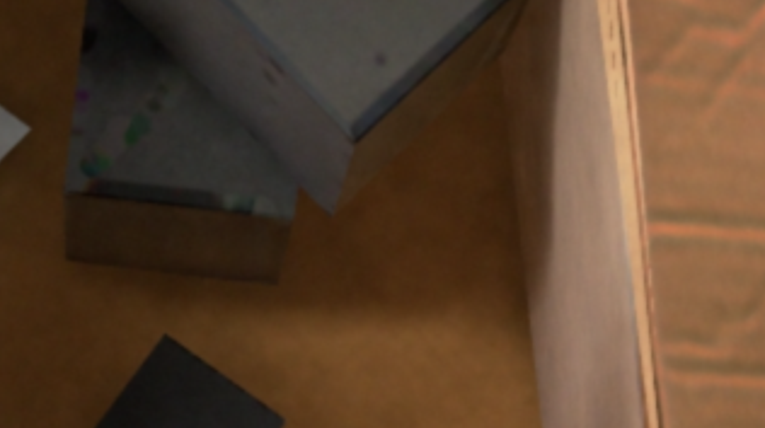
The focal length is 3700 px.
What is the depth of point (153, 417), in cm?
113.0
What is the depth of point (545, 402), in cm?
118.8
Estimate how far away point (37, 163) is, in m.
1.21
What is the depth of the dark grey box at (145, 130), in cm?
111.4
